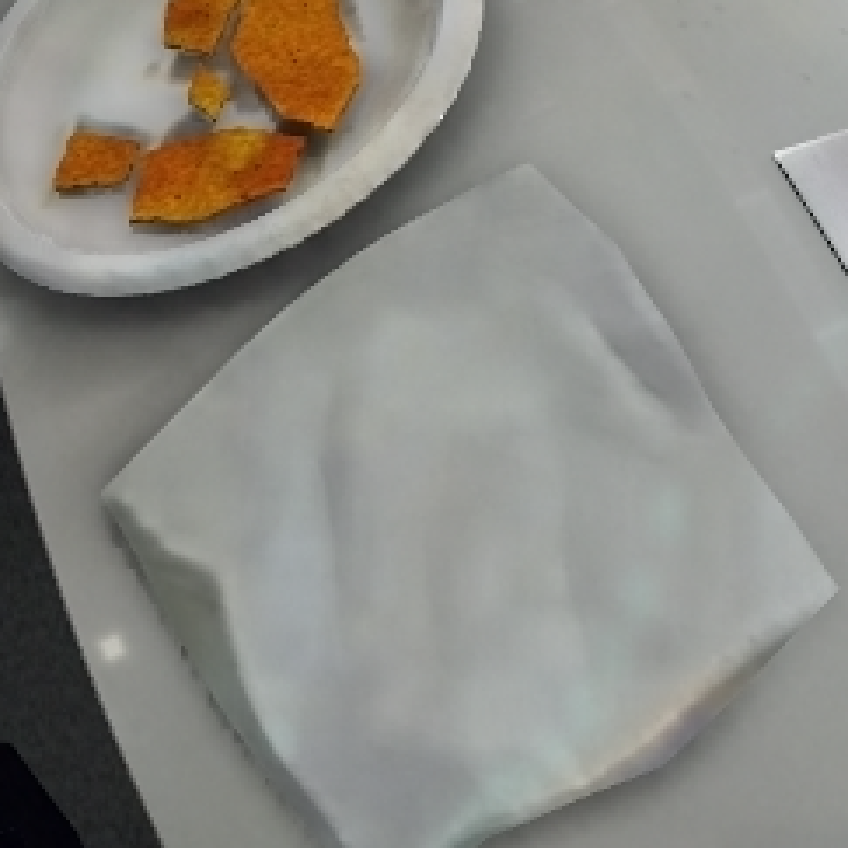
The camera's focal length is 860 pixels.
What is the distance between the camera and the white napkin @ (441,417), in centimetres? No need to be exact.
18 cm
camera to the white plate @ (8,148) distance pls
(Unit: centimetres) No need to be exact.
19 cm
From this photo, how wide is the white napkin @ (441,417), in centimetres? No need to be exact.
13 cm
